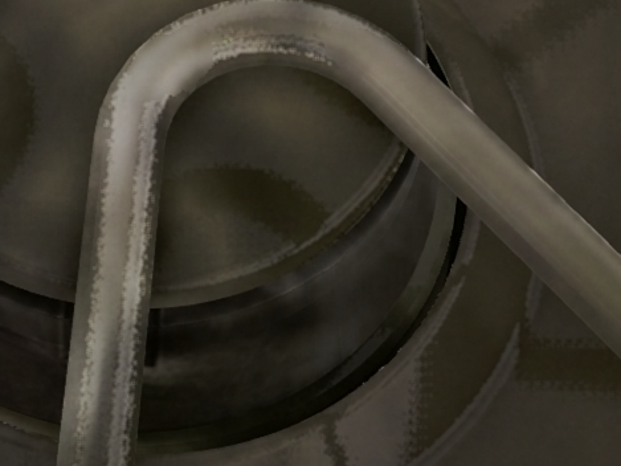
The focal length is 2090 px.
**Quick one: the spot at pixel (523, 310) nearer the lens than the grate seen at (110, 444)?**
No

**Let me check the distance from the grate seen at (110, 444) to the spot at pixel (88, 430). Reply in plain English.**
They're about 2 mm apart.

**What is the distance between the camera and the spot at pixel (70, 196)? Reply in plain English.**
Roughly 219 mm.

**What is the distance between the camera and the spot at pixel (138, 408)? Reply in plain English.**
186 mm.

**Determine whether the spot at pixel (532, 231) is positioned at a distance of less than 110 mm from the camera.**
No

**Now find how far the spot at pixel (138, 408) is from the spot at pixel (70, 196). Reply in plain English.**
They're about 39 mm apart.

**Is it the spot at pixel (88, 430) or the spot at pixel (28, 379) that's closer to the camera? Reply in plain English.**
The spot at pixel (88, 430).

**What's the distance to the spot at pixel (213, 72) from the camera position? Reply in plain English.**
I'd estimate 204 mm.

